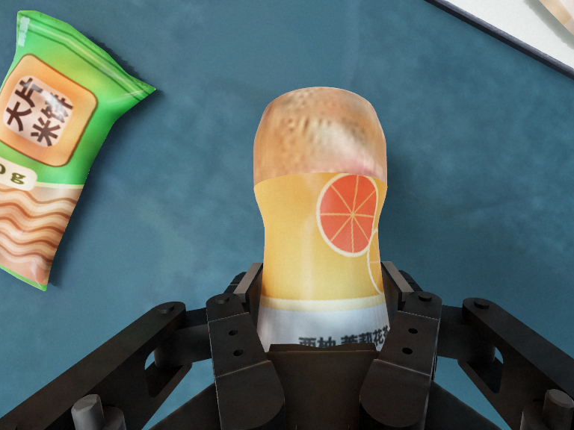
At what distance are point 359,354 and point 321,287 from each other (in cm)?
3.6

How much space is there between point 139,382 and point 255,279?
54mm

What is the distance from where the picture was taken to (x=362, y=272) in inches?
4.50

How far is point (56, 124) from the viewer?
21.6cm

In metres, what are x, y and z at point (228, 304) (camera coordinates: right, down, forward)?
(-0.021, 0.033, 0.107)

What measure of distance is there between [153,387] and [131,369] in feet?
0.061

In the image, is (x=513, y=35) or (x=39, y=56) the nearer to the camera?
(x=513, y=35)

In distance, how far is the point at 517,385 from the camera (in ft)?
0.230

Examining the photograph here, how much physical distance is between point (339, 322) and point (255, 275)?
4.6cm

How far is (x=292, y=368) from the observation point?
74 mm

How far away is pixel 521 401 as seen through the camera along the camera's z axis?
6.9 centimetres

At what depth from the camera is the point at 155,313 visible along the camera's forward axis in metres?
0.105

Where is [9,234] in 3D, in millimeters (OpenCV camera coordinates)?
(-203, 14, 238)

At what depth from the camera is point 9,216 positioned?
0.764 feet

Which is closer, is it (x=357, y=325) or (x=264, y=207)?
(x=357, y=325)

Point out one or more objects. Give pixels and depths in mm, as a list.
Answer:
- snack bag (42, 194): 231 mm

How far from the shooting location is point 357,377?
6.8 centimetres

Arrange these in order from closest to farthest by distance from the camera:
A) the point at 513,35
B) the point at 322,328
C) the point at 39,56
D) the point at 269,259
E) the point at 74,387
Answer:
1. the point at 74,387
2. the point at 322,328
3. the point at 269,259
4. the point at 513,35
5. the point at 39,56
